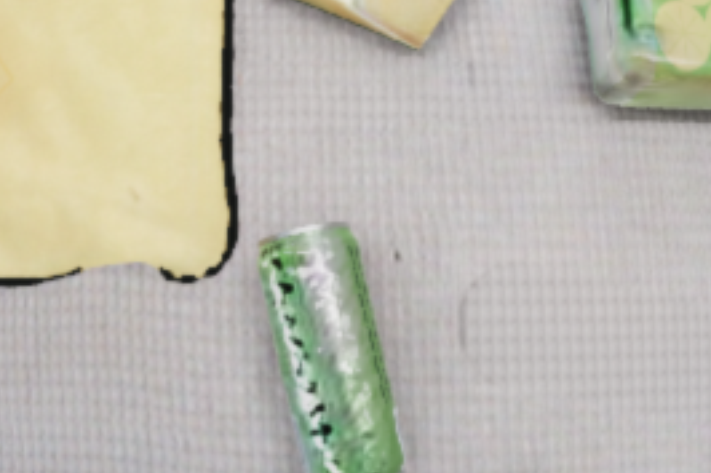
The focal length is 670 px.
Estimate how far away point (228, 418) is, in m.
0.387
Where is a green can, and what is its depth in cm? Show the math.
Location: (346, 388)
Edge pixels: (280, 371), (381, 348)
Size in the image = √((381 - 280)² + (371 - 348)²) = 104 px
Physical size ≈ 5.4 cm
Distance from the camera = focal length × physical size / size in the image = 670 × 5.4 / 104 = 34.8 cm
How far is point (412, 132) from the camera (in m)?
0.405
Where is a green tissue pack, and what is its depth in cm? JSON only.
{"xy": [701, 12], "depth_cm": 34.9}
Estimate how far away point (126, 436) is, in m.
0.385
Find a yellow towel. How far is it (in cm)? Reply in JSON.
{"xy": [25, 25], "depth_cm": 40.8}
